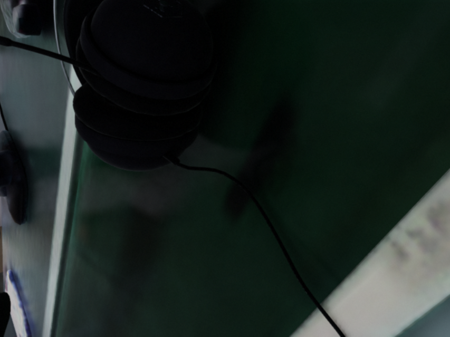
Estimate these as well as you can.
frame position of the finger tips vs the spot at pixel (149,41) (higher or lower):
lower
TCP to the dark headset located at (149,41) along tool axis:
20.9 cm
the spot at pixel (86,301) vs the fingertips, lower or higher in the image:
lower
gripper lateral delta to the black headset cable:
right: 4.4 cm
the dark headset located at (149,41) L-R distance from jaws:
left: 4.0 cm
